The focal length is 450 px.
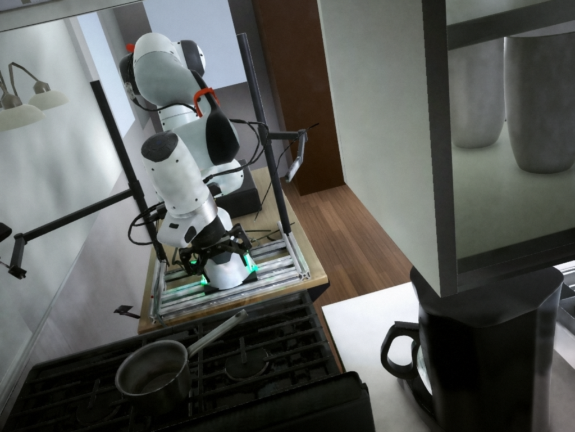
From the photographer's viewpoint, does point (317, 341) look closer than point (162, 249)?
Yes

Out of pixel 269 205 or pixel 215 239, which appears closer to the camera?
pixel 215 239

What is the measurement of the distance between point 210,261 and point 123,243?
4.134 feet

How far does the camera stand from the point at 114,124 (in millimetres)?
1443

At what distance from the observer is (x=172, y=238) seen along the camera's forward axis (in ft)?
2.72

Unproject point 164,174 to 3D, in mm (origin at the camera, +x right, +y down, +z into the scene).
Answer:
(-212, -72, 776)

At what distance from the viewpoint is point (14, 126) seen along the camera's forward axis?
1.29 meters

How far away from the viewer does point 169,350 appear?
3.377 ft

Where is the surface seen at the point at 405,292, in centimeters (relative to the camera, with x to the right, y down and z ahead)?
(30.9, 20.0, 118.5)

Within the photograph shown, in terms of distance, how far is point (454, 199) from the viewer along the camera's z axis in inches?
20.23

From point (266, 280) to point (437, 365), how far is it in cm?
75.0

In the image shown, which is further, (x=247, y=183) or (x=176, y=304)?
(x=247, y=183)

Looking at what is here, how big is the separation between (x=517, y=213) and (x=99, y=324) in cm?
178.1

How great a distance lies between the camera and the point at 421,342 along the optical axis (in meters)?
0.74

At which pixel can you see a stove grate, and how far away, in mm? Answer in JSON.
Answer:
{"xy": [259, 305], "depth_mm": 1209}

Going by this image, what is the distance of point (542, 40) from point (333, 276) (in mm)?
2516

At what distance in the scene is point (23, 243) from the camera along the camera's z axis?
1.33 metres

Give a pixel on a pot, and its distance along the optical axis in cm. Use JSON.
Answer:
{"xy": [168, 365], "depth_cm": 104.7}

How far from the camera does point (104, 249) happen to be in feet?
7.01
